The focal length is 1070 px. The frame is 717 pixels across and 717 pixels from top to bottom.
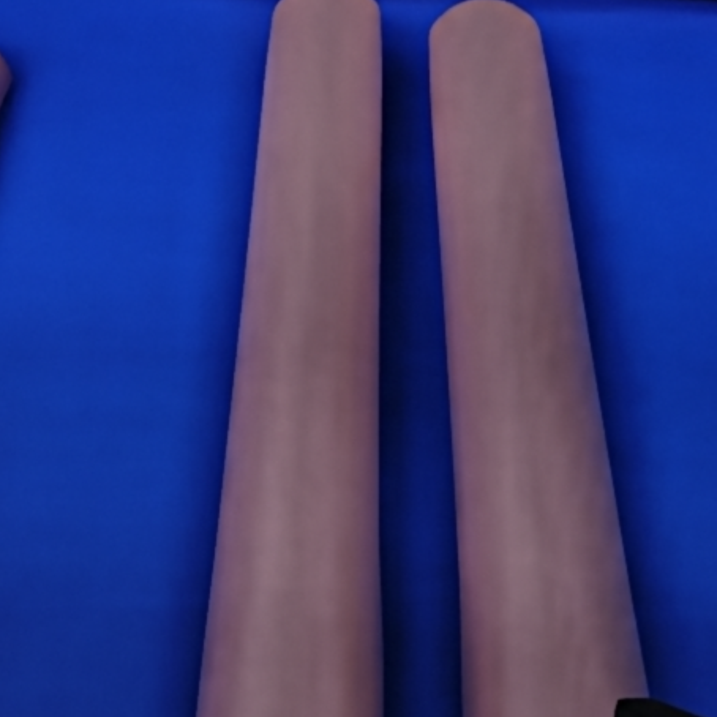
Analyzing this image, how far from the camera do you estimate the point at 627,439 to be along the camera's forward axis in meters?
0.202

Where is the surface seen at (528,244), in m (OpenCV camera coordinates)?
(0.032, -0.022, 0.201)

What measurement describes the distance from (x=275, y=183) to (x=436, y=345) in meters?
0.046

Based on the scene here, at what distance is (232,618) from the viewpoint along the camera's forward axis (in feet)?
0.571

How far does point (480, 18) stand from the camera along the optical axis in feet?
0.766

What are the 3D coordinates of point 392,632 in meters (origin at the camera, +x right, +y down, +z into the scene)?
(0.006, 0.045, 0.187)

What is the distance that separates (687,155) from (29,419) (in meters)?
0.151

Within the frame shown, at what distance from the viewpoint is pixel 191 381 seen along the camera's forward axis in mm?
215

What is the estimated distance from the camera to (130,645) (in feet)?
0.621

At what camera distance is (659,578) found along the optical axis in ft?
0.618

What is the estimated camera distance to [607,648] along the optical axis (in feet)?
0.548

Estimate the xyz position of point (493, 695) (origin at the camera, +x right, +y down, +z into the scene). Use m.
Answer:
(0.020, 0.049, 0.166)

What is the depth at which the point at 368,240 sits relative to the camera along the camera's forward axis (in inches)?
8.26

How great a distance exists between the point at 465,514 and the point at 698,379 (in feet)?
0.190

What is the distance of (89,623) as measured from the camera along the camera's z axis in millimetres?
192
